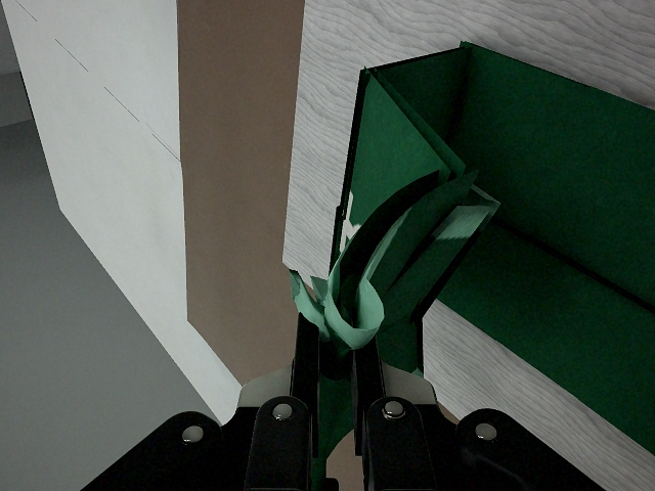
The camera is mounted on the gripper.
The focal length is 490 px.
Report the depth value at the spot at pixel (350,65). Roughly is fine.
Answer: In camera coordinates, the spot at pixel (350,65) has a depth of 32 cm.
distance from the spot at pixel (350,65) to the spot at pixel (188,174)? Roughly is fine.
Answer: Measured in 3D, the distance from the spot at pixel (350,65) to the spot at pixel (188,174) is 52 cm.
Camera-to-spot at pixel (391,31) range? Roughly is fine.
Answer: In this image, the depth of the spot at pixel (391,31) is roughly 29 cm.
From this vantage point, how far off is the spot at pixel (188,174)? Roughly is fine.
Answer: The spot at pixel (188,174) sits 79 cm from the camera.
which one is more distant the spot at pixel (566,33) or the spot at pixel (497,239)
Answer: Of the pair the spot at pixel (566,33) and the spot at pixel (497,239), the one farther out is the spot at pixel (497,239).
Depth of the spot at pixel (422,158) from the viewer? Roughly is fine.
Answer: The distance between the camera and the spot at pixel (422,158) comes out to 18 cm.
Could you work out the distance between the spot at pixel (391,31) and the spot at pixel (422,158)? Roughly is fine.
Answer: The direct distance between the spot at pixel (391,31) and the spot at pixel (422,158) works out to 14 cm.
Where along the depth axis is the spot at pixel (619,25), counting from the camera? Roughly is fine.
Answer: The camera sees the spot at pixel (619,25) at a depth of 21 cm.
